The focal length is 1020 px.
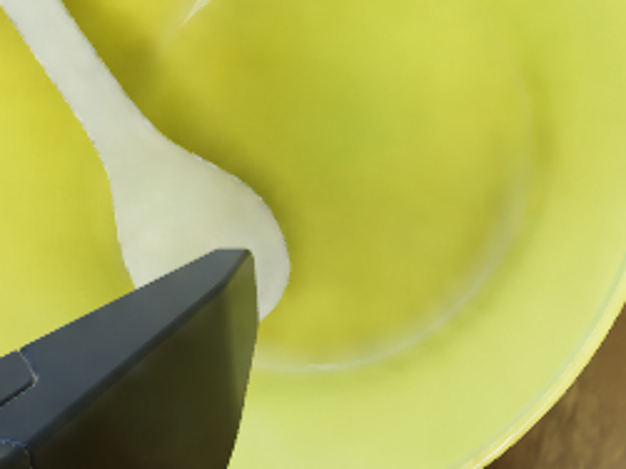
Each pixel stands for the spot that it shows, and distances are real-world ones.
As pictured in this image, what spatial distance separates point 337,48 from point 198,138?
0.044 meters

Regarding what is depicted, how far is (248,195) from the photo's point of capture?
0.855ft

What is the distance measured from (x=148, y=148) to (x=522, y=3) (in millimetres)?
96

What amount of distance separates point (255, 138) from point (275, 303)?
4.4 centimetres

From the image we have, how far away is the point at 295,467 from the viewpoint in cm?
21.8

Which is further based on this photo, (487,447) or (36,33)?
(36,33)

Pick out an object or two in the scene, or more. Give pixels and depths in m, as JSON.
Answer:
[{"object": "white spoon", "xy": [148, 175], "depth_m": 0.254}]

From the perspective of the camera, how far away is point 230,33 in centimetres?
27.8

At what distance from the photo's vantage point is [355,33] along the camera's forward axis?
0.880 ft

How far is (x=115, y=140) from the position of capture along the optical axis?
24.7 cm

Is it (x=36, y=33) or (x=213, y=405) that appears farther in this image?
(x=36, y=33)

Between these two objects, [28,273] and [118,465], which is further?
[28,273]

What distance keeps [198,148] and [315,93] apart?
3.5cm

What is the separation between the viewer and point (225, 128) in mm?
276

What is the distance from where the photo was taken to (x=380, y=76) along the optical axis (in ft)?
0.870

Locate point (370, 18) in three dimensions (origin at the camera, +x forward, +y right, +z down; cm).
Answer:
(26.8, 1.5, -5.7)

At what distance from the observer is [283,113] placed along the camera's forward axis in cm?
27.1

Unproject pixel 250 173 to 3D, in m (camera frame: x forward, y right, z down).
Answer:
(0.272, -0.016, -0.016)
